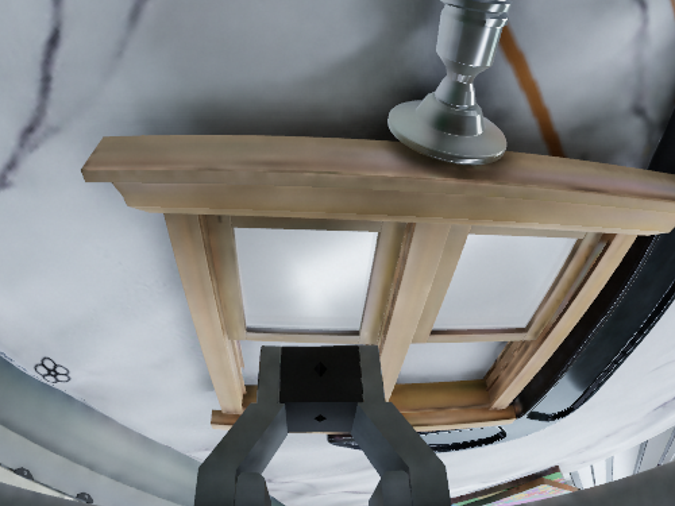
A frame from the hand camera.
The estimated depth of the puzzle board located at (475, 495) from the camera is 363 mm.
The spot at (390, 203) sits 97 mm from the camera.
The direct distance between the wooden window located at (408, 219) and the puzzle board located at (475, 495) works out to 369 mm.
